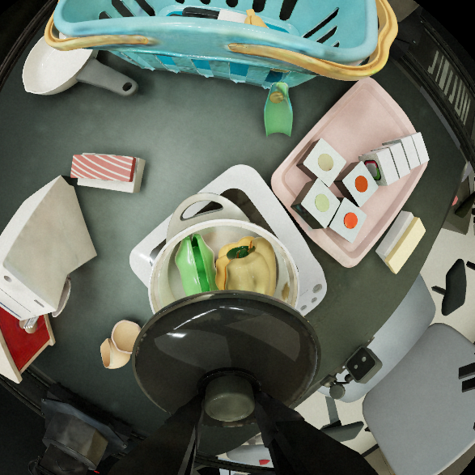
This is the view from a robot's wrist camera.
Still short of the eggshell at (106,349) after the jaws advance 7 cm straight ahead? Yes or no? yes
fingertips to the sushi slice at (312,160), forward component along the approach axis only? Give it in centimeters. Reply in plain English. The axial distance from the jaws to the sushi slice at (312,160) is 13.0 cm.
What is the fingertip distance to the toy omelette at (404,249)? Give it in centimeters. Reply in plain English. The straight-line distance between the gripper tips and the toy omelette at (404,249) is 25.9 cm.
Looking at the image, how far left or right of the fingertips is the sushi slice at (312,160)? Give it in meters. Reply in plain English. Lining my fingers up with the sushi slice at (312,160) takes a sideways move of 0.087 m to the right.
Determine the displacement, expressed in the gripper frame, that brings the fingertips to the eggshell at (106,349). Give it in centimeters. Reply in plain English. In the end effector's own frame, reaching the eggshell at (106,349) takes a move of 16.4 cm to the left, 10.2 cm down and 15.0 cm forward.
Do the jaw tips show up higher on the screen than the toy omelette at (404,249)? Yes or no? No.
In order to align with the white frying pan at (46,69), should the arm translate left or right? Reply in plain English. In this image, the white frying pan at (46,69) sits on the gripper's left.
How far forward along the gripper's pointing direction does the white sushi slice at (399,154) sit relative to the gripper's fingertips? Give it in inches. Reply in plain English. Ignoring sideways offset, the white sushi slice at (399,154) is ahead of the fingertips along the tool axis by 4.4 in.
